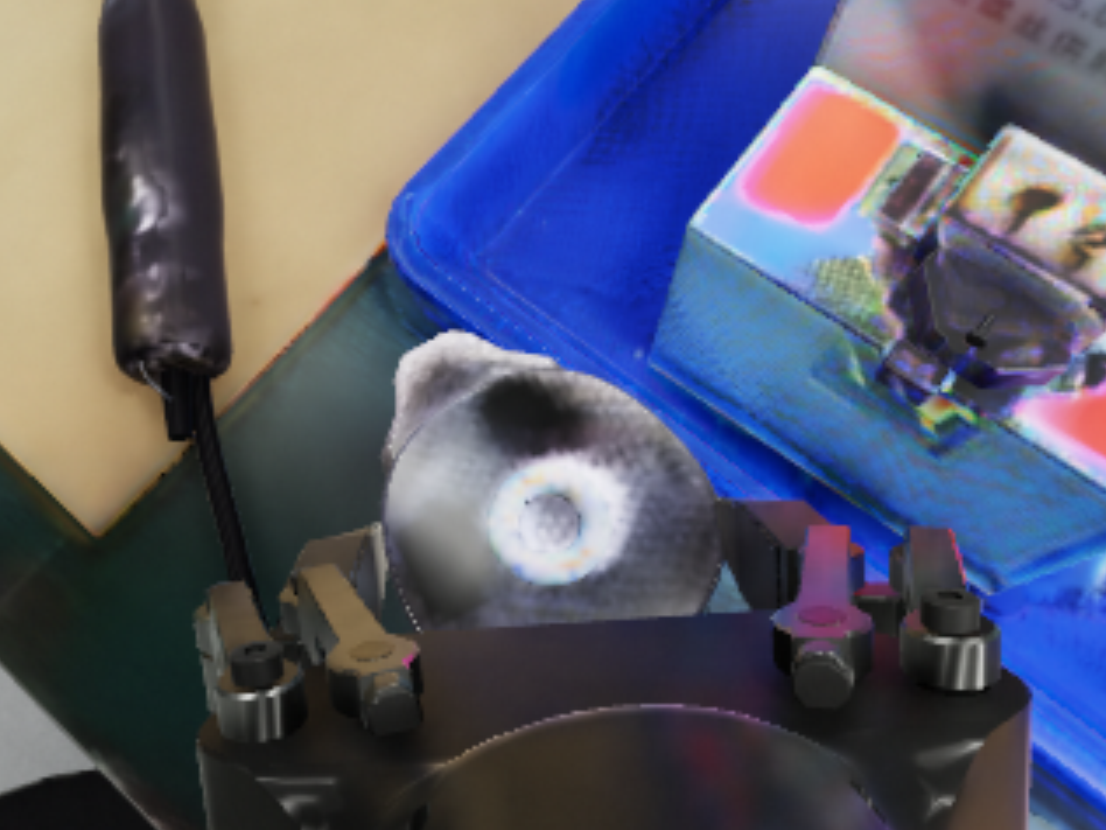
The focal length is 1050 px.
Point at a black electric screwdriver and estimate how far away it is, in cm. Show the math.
Position in the image: (152, 12)
Endpoints: (98, 120), (213, 113)
Span in pixels = sqrt((213 - 98)^2 + (120 - 113)^2) = 115 px
Real span: about 3.6 cm
Distance = focal length * real span / span in pixels = 1050 * 3.6 / 115 = 32.9 cm
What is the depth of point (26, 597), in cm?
32.9
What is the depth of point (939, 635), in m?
0.112
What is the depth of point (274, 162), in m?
0.368
